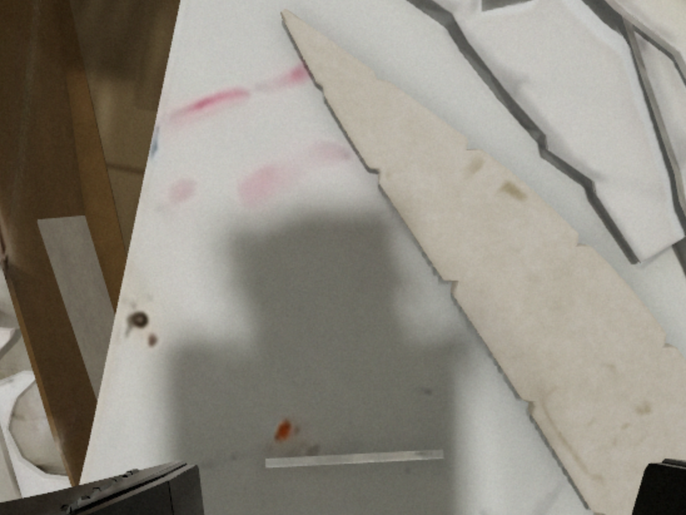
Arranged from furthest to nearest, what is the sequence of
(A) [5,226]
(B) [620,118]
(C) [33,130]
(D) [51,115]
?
(D) [51,115] → (C) [33,130] → (A) [5,226] → (B) [620,118]

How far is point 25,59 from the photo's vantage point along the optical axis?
669 millimetres

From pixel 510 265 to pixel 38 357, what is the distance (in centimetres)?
38.8

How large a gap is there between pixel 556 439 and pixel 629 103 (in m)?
0.131

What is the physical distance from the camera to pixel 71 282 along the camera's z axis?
0.697m

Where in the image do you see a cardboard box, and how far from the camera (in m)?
(15, 15), 0.660 m

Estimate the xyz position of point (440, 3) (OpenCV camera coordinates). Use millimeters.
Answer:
(36, -95, 305)

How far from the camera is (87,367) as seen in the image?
26.69 inches

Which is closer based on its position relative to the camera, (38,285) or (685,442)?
(685,442)

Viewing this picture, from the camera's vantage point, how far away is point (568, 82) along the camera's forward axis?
307mm

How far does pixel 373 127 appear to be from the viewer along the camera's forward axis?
1.027 feet

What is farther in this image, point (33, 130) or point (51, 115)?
point (51, 115)

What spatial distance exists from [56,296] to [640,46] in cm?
50.2

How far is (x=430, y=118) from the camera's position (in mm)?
313

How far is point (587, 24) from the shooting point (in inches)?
11.81

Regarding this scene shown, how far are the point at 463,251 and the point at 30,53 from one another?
50.9 cm

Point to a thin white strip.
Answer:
(304, 461)

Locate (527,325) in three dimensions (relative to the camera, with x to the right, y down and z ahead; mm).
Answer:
(71, 26, 321)

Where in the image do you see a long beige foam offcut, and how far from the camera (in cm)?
(510, 281), 31.9 cm

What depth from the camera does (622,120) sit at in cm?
30.8
